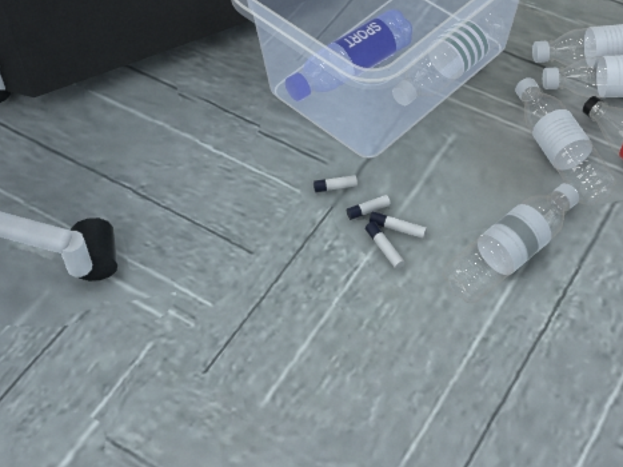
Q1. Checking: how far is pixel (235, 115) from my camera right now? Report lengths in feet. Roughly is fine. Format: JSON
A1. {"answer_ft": 5}

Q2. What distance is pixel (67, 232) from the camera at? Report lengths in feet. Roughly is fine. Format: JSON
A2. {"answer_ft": 4}

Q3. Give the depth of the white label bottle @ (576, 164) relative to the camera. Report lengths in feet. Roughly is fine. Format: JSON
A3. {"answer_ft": 5}

